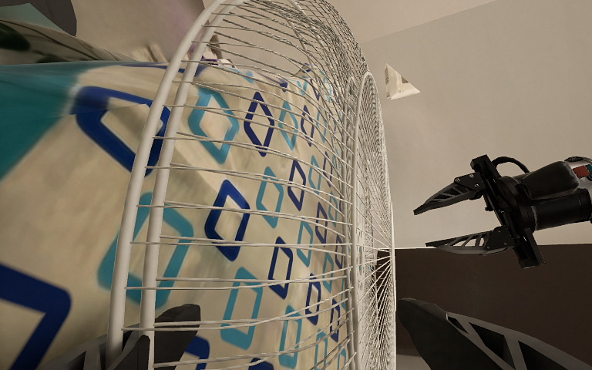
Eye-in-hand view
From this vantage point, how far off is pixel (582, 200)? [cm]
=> 31
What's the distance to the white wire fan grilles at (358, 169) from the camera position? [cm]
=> 30
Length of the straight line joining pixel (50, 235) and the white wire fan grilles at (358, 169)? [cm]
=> 26
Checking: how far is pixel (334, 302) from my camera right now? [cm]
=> 41
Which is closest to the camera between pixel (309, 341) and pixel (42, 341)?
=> pixel (42, 341)
